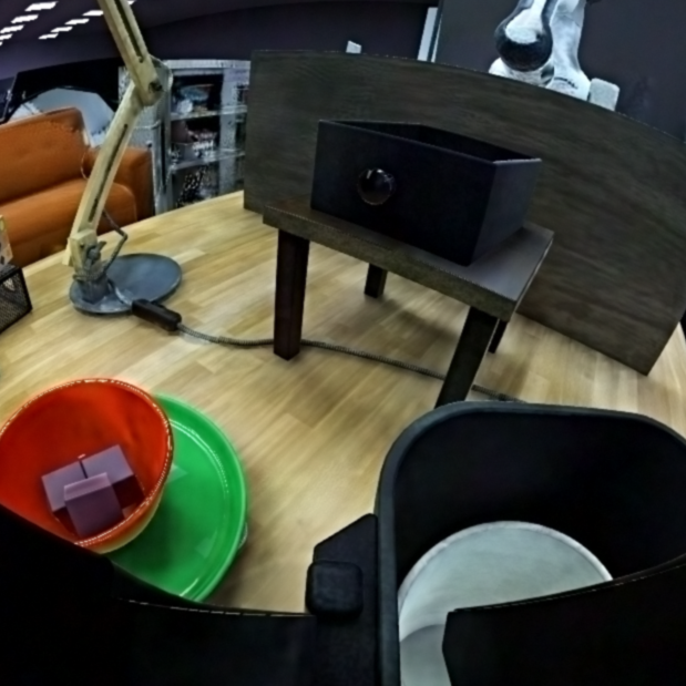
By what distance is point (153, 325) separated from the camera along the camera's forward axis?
39.7 centimetres

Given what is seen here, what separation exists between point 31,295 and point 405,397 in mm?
476

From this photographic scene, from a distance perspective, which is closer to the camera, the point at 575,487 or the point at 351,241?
the point at 575,487

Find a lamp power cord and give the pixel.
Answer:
(333, 346)

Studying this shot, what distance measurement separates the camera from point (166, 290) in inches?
17.03

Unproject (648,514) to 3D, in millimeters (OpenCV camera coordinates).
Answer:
(122, 68, 119)

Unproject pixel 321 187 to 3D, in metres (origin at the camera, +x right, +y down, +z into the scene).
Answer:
(-0.015, -0.112, 0.278)

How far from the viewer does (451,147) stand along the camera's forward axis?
354 millimetres

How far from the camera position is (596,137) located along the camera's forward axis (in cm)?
35.0

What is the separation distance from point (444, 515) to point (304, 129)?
57.9 centimetres

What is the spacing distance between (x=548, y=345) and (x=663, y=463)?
0.37 meters

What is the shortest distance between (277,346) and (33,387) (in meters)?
0.24

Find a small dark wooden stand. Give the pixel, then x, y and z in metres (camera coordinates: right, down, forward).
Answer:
(525,252), at (0.142, -0.071, 0.289)

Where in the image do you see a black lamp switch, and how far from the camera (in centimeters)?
[160,318], 38.1 centimeters

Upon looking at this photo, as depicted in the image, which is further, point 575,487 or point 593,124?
point 593,124

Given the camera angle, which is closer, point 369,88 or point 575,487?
point 575,487

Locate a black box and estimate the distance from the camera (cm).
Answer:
(391, 185), 23.8 cm

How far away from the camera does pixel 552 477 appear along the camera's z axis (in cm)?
13.0

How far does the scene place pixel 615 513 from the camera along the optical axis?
0.434ft

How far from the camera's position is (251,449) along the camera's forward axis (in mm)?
291

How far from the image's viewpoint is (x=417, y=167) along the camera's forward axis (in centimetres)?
22.6
